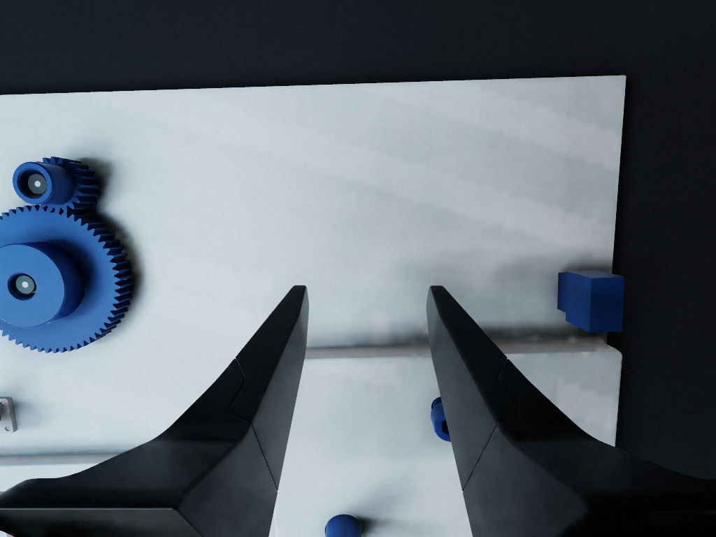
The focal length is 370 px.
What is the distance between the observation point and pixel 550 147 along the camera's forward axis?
0.154 m

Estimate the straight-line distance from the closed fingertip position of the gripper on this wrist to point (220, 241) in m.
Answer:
0.077

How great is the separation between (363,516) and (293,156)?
160 millimetres

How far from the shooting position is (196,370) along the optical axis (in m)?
0.168

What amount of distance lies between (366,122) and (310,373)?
0.107m

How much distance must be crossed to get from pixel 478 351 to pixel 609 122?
4.98 inches

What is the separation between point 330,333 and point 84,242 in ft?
0.354

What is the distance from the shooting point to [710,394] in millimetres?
176

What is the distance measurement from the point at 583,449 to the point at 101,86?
0.674 feet

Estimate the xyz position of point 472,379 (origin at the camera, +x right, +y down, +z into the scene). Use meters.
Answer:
(0.026, 0.025, 0.083)

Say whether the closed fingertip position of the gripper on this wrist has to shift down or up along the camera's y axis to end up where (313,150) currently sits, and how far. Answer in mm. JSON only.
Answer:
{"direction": "up", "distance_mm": 59}

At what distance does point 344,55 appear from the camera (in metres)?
0.154

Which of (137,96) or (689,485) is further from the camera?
(137,96)

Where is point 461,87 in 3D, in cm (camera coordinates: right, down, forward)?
(4.2, -7.4, 15.0)

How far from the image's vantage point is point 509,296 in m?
0.163

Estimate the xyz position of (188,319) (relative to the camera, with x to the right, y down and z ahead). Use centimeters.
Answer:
(-7.6, 2.3, 16.5)

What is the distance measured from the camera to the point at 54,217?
0.148 m

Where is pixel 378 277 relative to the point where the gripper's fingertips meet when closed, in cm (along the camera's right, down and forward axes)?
(0.6, -0.5, 4.1)

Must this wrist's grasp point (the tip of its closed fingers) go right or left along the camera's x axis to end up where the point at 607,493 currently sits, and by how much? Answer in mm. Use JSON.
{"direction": "right", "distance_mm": 31}

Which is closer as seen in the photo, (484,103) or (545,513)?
(545,513)

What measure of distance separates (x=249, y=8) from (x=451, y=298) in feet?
0.470

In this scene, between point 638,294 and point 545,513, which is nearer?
point 545,513

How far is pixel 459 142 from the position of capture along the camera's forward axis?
15.3 cm

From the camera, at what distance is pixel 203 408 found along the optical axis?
7.5cm

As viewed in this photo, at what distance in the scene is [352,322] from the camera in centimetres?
16.5
